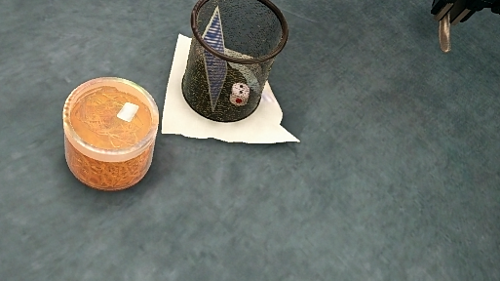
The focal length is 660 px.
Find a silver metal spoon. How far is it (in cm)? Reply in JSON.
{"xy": [443, 45], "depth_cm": 62.7}
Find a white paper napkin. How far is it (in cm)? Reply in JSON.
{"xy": [270, 117], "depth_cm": 65.4}
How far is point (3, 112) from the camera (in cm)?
62.1
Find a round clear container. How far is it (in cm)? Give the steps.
Pixel: (87, 171)
Edge pixels: (66, 160), (149, 164)
Size in pixels = √((149 - 66)² + (164 - 160)²) = 83 px
Real size ≈ 7.4 cm
Depth = focal length × real size / size in pixels = 660 × 7.4 / 83 = 58.8 cm
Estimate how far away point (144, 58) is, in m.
0.679
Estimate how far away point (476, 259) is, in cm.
60.9
